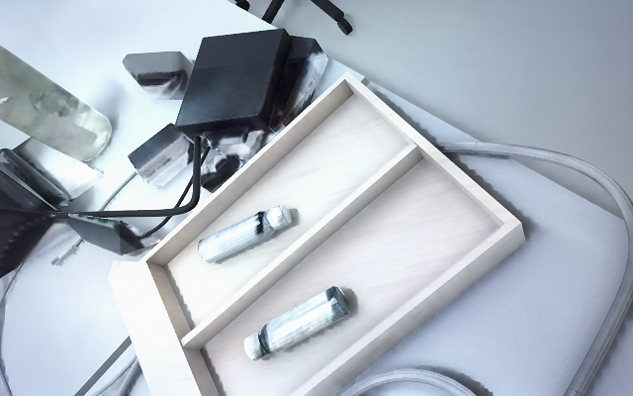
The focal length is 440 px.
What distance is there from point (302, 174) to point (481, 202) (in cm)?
15.6

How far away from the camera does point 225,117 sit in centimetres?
41.6

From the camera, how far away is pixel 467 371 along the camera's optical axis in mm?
276

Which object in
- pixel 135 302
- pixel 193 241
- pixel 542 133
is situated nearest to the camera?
pixel 135 302

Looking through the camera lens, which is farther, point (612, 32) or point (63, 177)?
point (612, 32)

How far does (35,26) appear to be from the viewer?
904 mm

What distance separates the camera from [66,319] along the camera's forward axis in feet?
1.549

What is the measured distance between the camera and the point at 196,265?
1.261 ft

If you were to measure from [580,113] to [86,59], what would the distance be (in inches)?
41.57

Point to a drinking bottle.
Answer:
[80,122]

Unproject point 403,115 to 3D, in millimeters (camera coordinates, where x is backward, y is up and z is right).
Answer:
(-383, 72, 75)

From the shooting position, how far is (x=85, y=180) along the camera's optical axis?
1.809ft

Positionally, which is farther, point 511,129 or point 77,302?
point 511,129

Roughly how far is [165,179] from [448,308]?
1.089 ft

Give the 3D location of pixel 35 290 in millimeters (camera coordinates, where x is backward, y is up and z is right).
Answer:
(-520, -109, -332)

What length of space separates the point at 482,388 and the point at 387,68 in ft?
4.072

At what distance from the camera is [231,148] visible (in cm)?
43.3

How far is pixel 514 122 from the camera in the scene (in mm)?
1115

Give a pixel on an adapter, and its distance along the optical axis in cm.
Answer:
(173, 156), 47.1 cm
